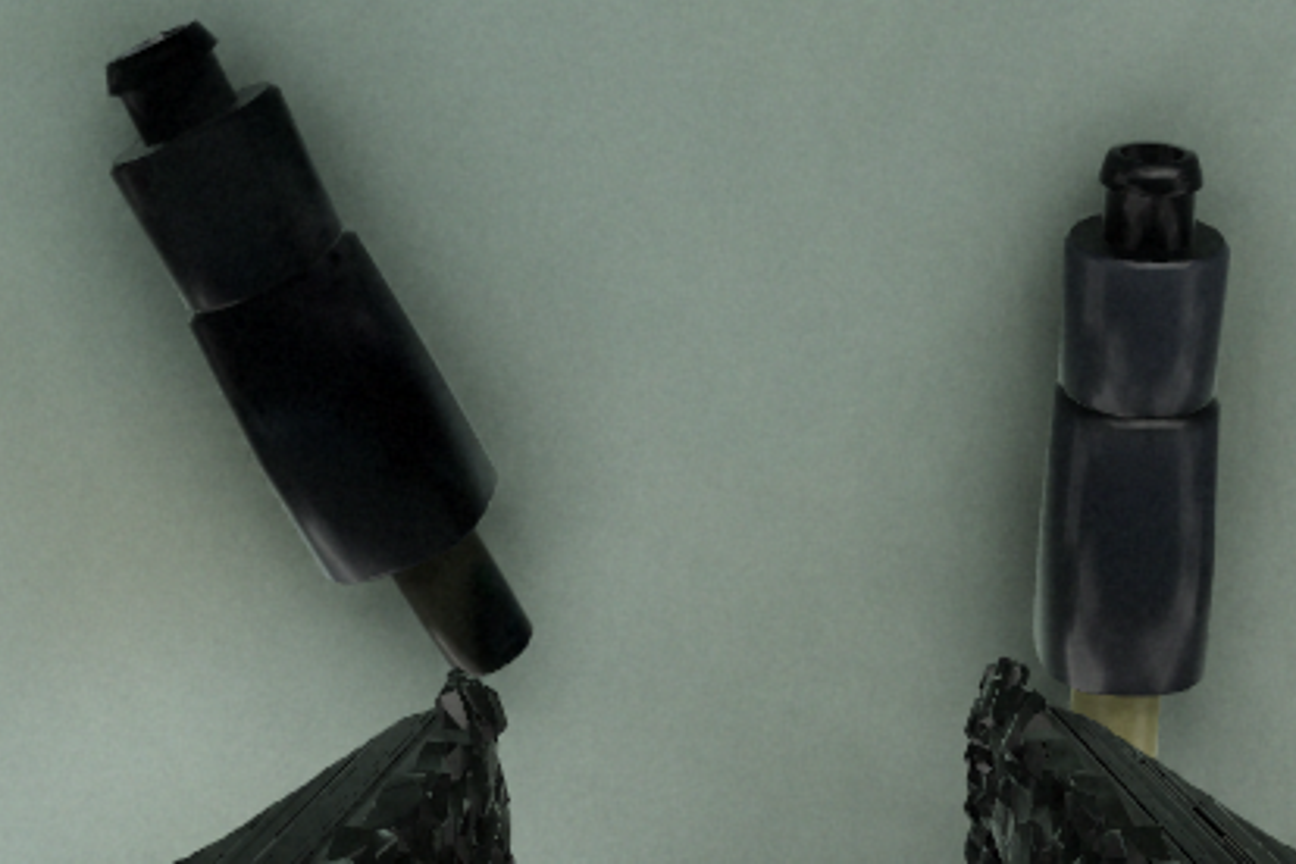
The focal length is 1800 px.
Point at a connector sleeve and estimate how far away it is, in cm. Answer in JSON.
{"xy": [298, 370], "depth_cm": 16.1}
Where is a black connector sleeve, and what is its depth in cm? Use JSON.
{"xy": [1134, 430], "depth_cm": 16.4}
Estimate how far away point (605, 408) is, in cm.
18.1
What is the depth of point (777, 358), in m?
0.179
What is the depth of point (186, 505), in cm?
18.6
